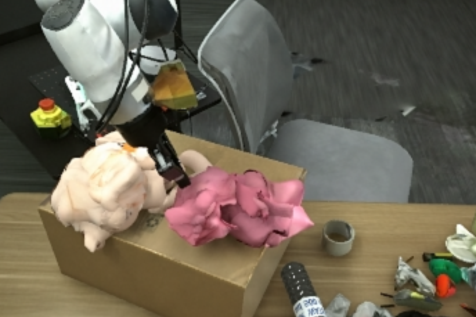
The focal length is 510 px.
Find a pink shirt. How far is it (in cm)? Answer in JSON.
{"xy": [233, 197], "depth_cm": 89.5}
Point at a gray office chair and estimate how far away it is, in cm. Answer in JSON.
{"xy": [253, 87], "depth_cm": 151.6}
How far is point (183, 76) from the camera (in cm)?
80.9
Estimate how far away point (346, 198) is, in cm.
163.4
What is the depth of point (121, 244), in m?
0.99
